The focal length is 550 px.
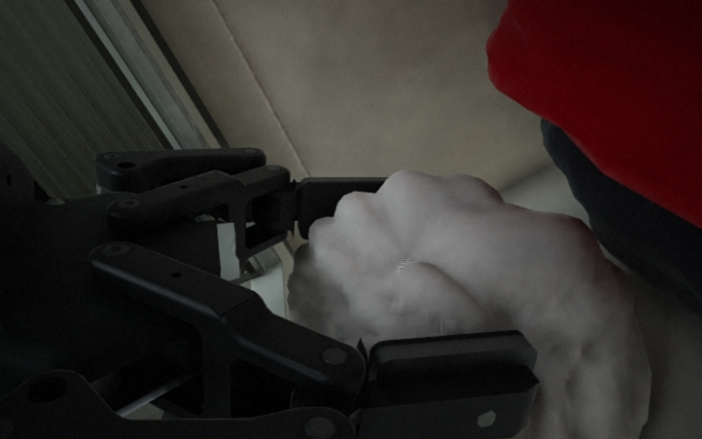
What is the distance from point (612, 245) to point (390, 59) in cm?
13.1

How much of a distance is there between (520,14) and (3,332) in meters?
0.146

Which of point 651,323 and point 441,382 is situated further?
point 651,323

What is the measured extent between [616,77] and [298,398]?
88 millimetres

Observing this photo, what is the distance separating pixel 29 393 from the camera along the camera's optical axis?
0.088 m

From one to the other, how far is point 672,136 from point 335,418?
7.6 cm

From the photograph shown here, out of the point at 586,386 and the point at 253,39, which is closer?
the point at 586,386

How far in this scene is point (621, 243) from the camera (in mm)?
188

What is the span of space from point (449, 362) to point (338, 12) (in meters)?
0.187

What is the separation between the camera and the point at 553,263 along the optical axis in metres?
0.136

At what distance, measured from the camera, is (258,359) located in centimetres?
10.5

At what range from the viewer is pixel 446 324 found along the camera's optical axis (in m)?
0.139

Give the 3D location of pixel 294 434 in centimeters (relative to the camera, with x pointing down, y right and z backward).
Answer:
(3.3, -0.9, -8.4)

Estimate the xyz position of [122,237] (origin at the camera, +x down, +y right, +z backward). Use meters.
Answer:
(0.005, -0.059, -0.142)

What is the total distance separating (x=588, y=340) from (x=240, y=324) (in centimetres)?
8.9

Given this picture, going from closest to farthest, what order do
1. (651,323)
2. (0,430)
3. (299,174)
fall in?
(0,430)
(651,323)
(299,174)

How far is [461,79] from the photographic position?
0.272 meters

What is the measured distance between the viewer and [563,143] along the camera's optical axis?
0.662ft

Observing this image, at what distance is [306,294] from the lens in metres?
0.167

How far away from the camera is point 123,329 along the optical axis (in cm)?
11.0

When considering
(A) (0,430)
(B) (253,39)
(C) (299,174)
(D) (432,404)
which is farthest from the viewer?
(C) (299,174)

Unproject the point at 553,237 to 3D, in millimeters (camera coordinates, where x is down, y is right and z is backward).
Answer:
(4, 51, -138)

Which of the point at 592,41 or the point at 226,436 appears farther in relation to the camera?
the point at 592,41
